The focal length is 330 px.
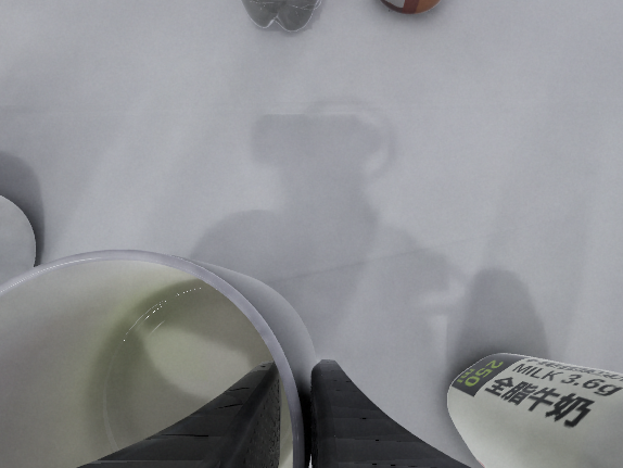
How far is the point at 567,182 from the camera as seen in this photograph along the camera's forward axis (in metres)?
0.215

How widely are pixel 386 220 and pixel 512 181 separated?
0.292ft

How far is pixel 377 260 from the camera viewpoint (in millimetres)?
206

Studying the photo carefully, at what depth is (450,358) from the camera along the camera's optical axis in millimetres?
190

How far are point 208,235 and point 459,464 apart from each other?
19.4 centimetres

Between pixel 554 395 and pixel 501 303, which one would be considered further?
pixel 501 303

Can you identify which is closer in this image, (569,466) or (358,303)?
(569,466)

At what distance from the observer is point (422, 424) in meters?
0.183

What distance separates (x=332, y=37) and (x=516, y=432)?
26.1 centimetres

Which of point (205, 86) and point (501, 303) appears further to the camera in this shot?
point (205, 86)

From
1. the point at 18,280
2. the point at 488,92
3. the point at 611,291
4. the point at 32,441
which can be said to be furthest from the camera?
the point at 488,92

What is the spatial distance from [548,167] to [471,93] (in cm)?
7.3

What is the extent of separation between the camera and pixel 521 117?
0.228 m

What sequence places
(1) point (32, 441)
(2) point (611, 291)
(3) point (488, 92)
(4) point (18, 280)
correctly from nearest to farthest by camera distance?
(4) point (18, 280) → (1) point (32, 441) → (2) point (611, 291) → (3) point (488, 92)

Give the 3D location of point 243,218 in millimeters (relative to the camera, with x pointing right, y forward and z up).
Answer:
(-43, 215, 10)

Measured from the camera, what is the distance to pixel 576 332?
0.192 metres

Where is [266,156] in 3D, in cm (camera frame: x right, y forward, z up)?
(-3.0, 22.5, 5.2)

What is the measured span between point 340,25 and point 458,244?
0.187 metres

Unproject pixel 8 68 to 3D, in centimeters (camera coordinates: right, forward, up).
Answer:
(-22.2, 24.8, 12.2)

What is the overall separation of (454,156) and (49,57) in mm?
303

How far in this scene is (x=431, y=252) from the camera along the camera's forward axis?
0.675 ft

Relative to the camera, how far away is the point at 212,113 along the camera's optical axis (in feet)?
0.770

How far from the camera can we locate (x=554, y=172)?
21.7cm
